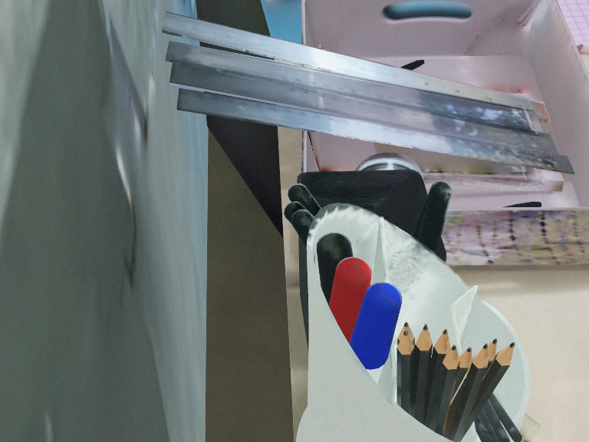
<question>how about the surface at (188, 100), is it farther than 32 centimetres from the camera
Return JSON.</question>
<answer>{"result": true}</answer>
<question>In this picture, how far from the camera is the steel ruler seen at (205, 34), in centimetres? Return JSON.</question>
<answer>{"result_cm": 74.5}</answer>
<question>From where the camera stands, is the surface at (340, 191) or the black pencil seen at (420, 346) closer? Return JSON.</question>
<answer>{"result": "black pencil seen at (420, 346)"}</answer>
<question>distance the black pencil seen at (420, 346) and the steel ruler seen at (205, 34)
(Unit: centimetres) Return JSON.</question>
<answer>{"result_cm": 43.1}</answer>
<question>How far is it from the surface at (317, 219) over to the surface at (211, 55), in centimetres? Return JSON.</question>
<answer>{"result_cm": 30.6}</answer>
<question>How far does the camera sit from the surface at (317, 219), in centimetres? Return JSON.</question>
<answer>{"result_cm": 46.1}</answer>
